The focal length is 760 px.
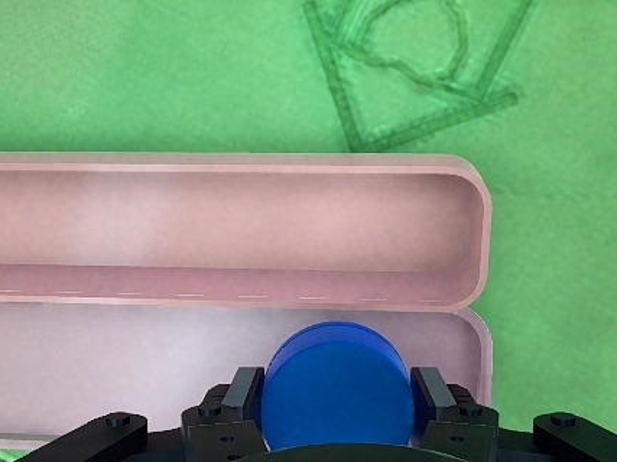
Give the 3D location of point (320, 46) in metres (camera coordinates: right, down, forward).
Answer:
(0.004, -0.059, 0.246)

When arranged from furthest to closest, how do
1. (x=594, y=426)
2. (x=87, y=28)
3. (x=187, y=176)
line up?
(x=87, y=28) > (x=187, y=176) > (x=594, y=426)

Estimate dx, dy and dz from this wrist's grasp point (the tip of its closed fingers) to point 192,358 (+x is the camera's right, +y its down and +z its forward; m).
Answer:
(-0.045, -0.007, 0.039)

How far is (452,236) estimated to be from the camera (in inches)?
9.15

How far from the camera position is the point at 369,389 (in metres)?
0.191

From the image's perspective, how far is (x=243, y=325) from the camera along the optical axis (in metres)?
0.239

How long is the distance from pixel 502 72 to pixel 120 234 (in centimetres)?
13.2

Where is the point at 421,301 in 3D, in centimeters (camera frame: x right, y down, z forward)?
(3.4, 2.1, 22.7)

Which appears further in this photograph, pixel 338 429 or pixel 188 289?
pixel 188 289

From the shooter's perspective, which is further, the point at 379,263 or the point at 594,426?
the point at 379,263

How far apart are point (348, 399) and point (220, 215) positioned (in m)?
0.076

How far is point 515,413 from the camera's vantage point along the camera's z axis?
0.777 ft

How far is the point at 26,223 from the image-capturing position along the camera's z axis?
24.8cm

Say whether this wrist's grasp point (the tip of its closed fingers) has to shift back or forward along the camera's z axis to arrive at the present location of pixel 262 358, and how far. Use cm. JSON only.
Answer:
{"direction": "forward", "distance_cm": 3.7}

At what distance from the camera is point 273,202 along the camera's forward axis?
0.235 meters

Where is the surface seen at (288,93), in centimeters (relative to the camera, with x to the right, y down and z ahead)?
(-0.7, -4.5, 24.7)

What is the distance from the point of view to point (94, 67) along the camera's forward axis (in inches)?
10.05

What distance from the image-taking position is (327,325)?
204mm

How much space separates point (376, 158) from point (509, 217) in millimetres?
52

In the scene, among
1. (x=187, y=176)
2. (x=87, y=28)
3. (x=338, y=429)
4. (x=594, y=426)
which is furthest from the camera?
(x=87, y=28)

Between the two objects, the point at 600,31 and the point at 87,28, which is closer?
the point at 600,31

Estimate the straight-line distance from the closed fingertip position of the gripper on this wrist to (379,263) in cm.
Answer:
5.4

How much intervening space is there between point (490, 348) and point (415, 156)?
0.204 ft

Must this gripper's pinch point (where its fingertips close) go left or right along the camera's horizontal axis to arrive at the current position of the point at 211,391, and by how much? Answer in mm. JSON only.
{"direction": "left", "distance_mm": 33}

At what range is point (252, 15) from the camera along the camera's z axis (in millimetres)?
249

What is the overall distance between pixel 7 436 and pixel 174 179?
101 mm

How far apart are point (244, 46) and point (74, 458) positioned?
151 mm
